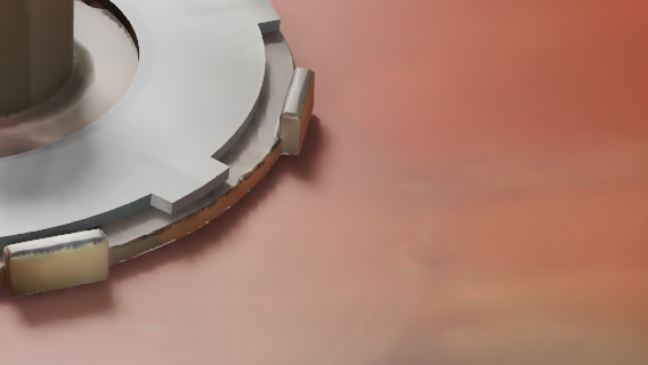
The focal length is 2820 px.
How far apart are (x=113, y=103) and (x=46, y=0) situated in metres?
0.018

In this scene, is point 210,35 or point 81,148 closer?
point 81,148

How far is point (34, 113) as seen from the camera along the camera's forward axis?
1.158 ft

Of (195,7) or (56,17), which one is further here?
(195,7)

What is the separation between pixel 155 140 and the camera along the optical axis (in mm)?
346

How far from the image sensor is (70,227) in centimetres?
33.1

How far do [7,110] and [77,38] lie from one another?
22 millimetres

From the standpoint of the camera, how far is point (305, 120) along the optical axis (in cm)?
35.4

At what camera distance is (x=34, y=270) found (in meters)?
0.325

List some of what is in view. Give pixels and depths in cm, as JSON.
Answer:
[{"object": "steel clutch ring", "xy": [173, 131], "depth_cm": 34.8}]

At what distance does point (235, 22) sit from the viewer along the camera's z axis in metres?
0.370

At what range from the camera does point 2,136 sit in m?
0.349

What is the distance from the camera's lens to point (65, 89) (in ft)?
1.173

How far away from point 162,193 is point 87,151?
0.013 meters

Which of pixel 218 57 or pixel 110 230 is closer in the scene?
pixel 110 230

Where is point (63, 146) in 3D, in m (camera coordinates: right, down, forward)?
(-0.032, -0.004, 0.344)

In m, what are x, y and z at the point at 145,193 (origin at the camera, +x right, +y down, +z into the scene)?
(-0.021, 0.001, 0.336)

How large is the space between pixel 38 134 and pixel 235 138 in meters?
0.025
